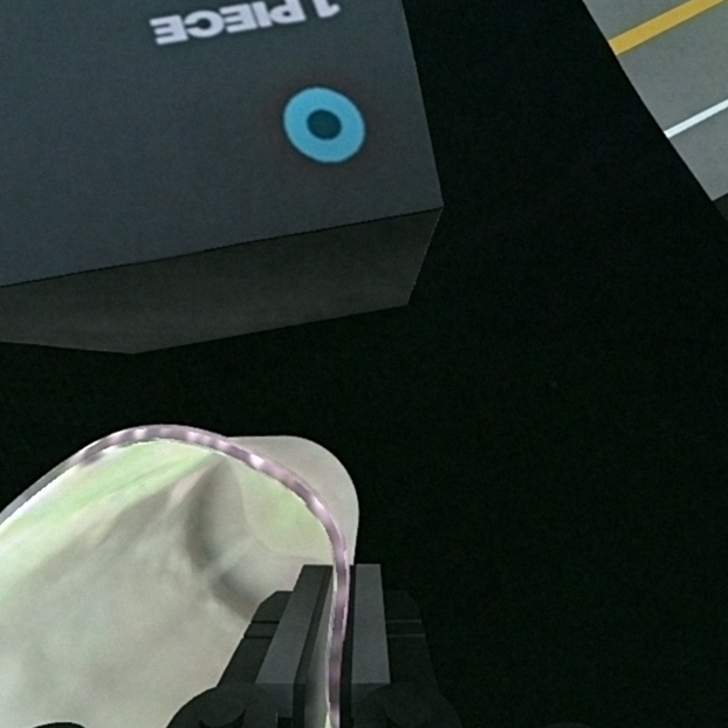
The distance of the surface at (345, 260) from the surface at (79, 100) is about 2.1 in.
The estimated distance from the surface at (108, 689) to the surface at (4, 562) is 1.6 in.
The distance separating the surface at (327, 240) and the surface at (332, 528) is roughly 1.8 in.
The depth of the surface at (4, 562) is 2.9 in.
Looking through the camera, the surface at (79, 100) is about 2.5 in away.
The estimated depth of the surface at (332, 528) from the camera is 2.5 in.
